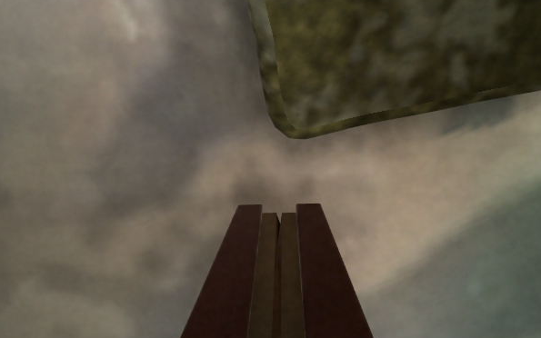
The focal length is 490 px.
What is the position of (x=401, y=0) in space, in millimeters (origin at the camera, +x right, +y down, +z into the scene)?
(17, -22, 62)

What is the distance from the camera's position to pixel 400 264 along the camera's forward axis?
0.363ft

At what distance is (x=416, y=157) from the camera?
98 millimetres

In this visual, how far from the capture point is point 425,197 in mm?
103

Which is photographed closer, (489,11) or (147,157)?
(489,11)

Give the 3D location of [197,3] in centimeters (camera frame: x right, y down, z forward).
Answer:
(-1.2, -2.8, 8.3)

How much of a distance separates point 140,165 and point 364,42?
52 mm

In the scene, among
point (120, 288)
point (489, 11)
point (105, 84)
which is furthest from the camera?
point (120, 288)

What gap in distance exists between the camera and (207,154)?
9.6 cm

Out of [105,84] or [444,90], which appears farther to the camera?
[105,84]

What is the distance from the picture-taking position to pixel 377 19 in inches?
2.49

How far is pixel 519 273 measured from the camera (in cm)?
11.4

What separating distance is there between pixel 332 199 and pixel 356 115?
3.5 centimetres

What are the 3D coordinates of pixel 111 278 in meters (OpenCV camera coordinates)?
(-0.035, 0.024, 0.108)

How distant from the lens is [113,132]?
93mm

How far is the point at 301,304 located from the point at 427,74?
0.039m

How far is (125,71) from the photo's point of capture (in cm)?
8.8

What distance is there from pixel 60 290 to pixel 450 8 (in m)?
0.095

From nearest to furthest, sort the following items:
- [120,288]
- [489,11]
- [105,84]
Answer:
[489,11], [105,84], [120,288]

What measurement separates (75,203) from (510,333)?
108 mm

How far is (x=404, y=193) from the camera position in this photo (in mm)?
102

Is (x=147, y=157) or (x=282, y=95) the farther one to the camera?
(x=147, y=157)

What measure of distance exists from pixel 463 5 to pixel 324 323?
1.79 inches
